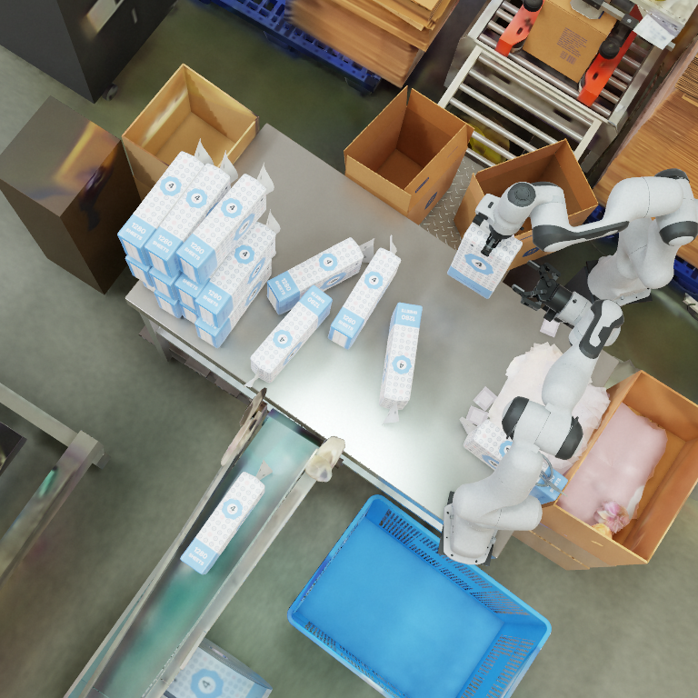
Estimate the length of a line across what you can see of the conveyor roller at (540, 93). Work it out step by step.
True size ~ 52.6 cm
Edge pixels: (478, 56), (590, 124)
Size in pixels = sqrt((590 - 478)**2 + (124 - 56)**2) = 131 px
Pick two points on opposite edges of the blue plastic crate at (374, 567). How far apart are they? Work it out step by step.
True size ~ 88.3 cm
Edge pixels: (328, 554), (513, 693)
Size in pixels = sqrt((513 - 328)**2 + (693 - 554)**2) = 231 px
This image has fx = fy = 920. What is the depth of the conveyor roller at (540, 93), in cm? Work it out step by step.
Distance = focal length * true size / size in pixels = 920 * 52.6 / 131 = 369.4 cm
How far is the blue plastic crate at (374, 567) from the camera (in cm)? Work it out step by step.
Distance = focal length * true size / size in pixels = 920 * 88.3 / 231 = 351.7 cm
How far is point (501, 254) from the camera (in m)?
2.654
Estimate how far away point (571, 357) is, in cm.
246.8
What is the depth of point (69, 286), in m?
3.825
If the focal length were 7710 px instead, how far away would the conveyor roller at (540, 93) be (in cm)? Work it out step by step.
Distance = focal length * true size / size in pixels = 7710 * 52.6 / 131 = 3095.8 cm
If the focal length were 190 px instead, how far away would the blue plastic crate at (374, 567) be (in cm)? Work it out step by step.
Distance = focal length * true size / size in pixels = 190 * 88.3 / 231 = 72.6 cm
